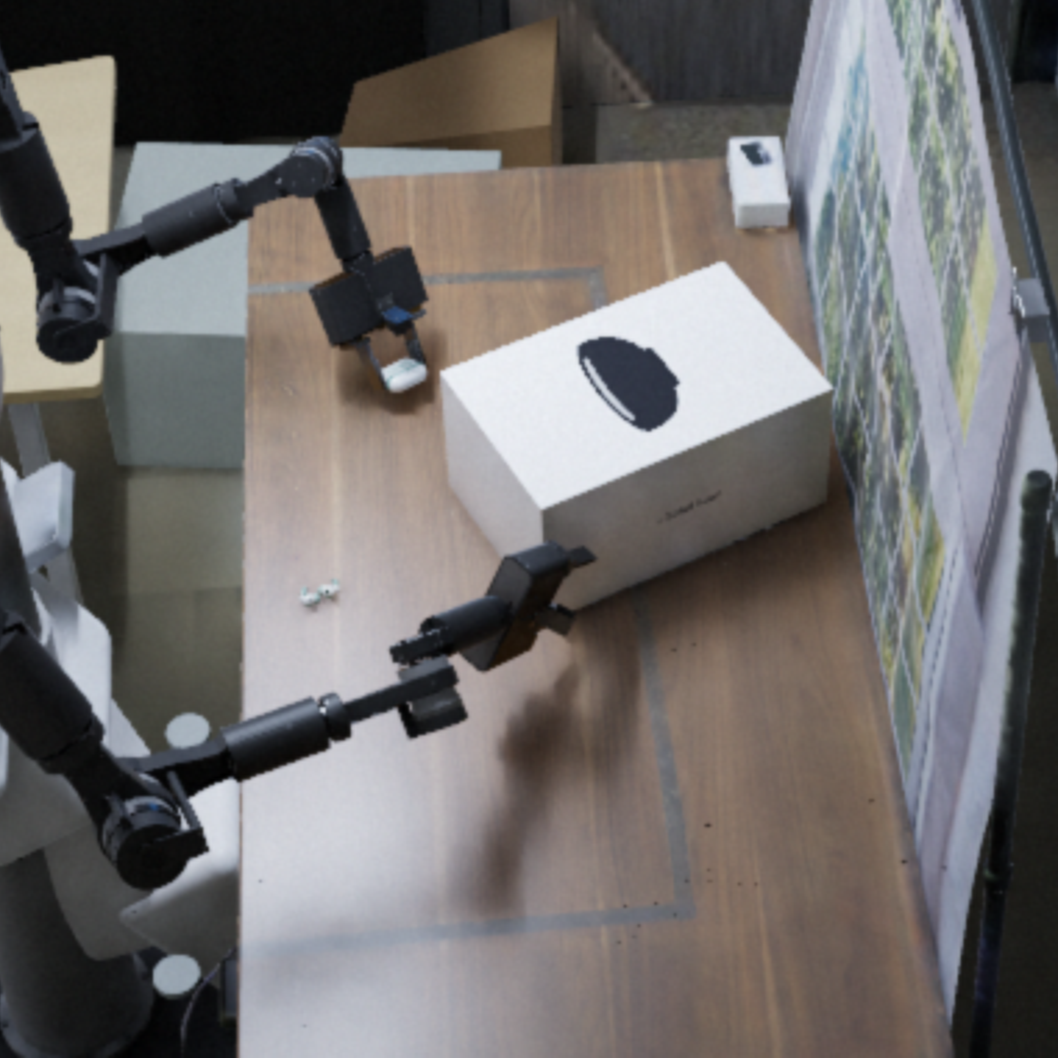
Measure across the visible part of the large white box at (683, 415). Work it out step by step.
True size ≈ 45.7 cm
Edges: (465, 508), (810, 361)
Size in the image = sqrt((810 - 465)^2 + (508 - 361)^2) = 375 px
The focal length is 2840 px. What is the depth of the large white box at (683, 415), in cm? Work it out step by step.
Depth = focal length * true size / size in the image = 2840 * 45.7 / 375 = 346.1 cm
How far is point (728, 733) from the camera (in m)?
3.256
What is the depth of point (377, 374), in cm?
356.8
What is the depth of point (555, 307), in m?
3.739
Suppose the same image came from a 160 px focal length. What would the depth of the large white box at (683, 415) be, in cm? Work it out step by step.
Depth = focal length * true size / size in the image = 160 * 45.7 / 375 = 19.5 cm
